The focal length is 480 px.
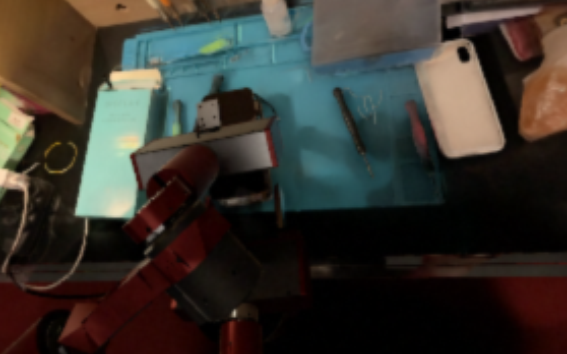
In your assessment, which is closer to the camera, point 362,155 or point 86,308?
point 86,308

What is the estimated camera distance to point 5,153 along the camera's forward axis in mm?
752

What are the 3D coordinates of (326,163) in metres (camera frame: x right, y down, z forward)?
(0.057, -0.021, 0.668)

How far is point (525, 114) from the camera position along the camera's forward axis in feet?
1.979

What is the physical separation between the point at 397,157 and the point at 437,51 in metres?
0.162

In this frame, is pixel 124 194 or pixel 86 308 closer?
pixel 86 308

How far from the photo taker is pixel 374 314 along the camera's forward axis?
1330mm

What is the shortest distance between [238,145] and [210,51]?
0.962 feet

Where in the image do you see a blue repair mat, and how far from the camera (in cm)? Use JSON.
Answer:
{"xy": [285, 70], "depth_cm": 71.3}

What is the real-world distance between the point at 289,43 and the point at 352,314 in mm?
858

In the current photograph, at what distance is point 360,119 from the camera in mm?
672

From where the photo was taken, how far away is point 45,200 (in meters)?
0.734

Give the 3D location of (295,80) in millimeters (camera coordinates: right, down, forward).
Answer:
(16, -147, 706)

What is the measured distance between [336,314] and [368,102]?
2.702 ft

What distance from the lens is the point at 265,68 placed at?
72.2 centimetres

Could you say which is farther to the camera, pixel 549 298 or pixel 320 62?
pixel 549 298

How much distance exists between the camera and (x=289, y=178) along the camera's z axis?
0.674 metres

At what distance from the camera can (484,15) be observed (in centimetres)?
66.1
